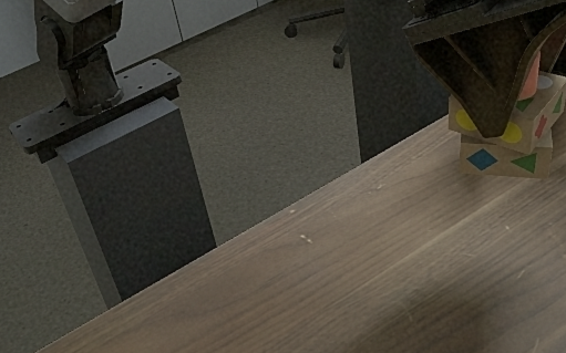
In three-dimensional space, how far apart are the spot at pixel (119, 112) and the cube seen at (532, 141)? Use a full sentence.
The cube seen at (532, 141) lies at a distance from the spot at pixel (119, 112) of about 477 millimeters.

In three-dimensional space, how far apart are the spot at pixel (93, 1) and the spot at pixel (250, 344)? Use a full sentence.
The spot at pixel (250, 344) lies at a distance from the spot at pixel (93, 1) of about 364 millimeters.

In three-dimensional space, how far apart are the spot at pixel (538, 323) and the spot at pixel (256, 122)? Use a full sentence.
The spot at pixel (256, 122) lies at a distance from the spot at pixel (538, 323) of about 1888 millimeters.

